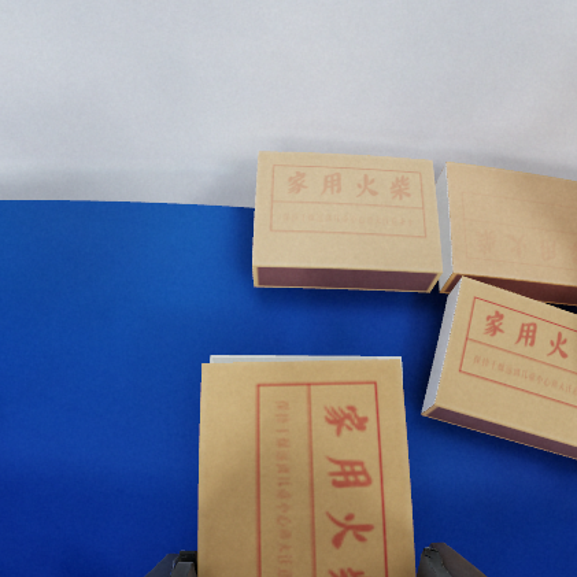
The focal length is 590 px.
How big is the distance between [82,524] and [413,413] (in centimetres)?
9.3

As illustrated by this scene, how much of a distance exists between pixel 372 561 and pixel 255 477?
0.94 inches

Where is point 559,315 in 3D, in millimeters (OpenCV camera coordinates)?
(73, 6, 147)

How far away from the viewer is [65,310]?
16.1cm

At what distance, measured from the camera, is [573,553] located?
0.137 metres

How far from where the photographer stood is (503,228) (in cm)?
15.7

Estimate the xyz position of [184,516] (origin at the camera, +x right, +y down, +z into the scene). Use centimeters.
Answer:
(-2.7, 5.7, 14.0)

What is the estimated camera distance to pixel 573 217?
159mm

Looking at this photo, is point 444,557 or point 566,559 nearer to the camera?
point 444,557

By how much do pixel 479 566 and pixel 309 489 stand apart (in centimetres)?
7.4

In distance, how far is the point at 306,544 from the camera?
0.089 meters

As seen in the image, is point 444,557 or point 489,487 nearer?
point 444,557

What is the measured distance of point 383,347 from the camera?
158mm

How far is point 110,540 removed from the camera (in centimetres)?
13.7

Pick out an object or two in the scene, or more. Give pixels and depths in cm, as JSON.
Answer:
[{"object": "tan matchbox", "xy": [326, 529], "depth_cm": 9.0}]

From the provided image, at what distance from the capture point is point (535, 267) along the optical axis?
0.152 m

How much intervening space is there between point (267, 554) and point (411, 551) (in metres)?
0.024
